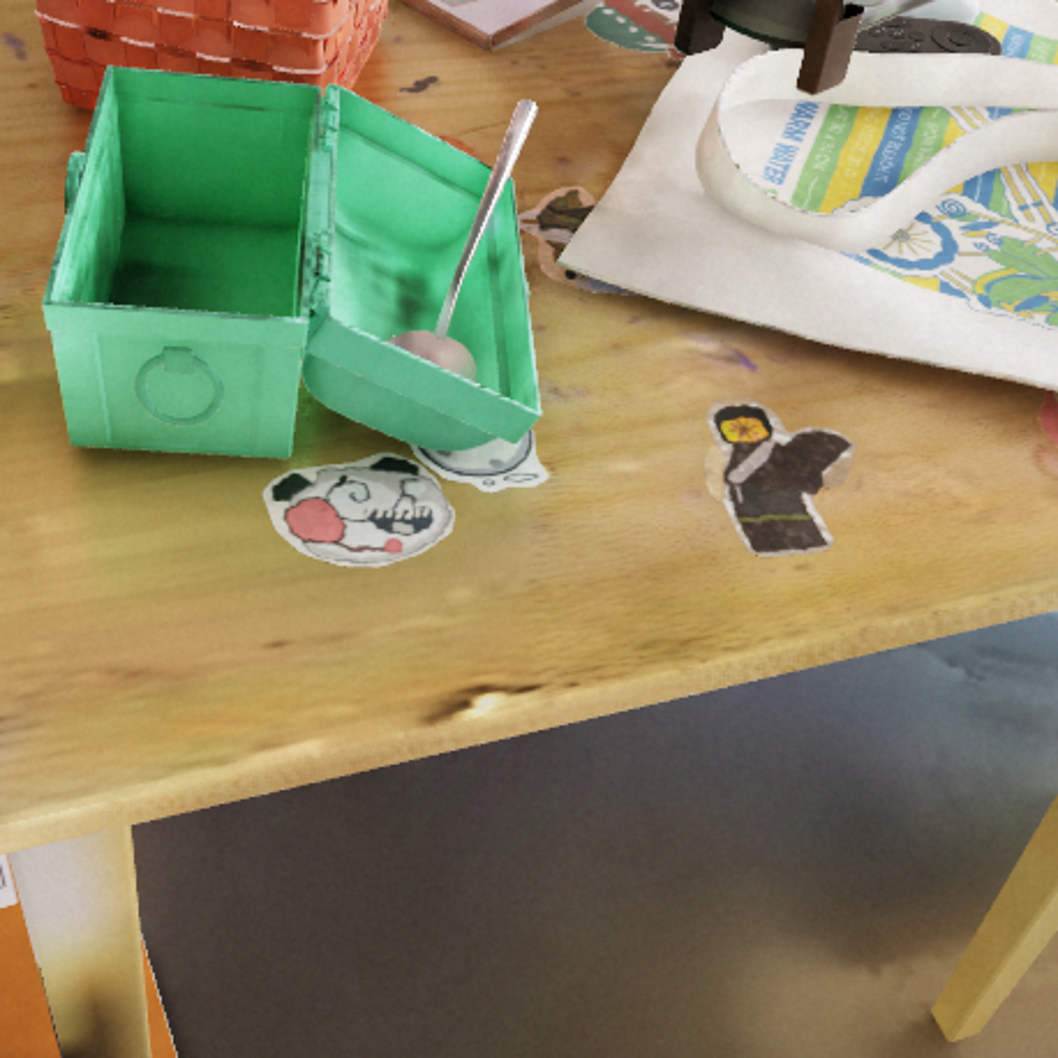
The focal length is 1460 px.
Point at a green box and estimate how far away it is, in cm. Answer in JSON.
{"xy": [185, 206], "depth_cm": 54.4}
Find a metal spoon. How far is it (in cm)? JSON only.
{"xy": [516, 135], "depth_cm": 54.9}
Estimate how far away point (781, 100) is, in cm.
65.9
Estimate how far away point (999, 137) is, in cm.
61.9
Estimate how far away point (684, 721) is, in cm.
107.5
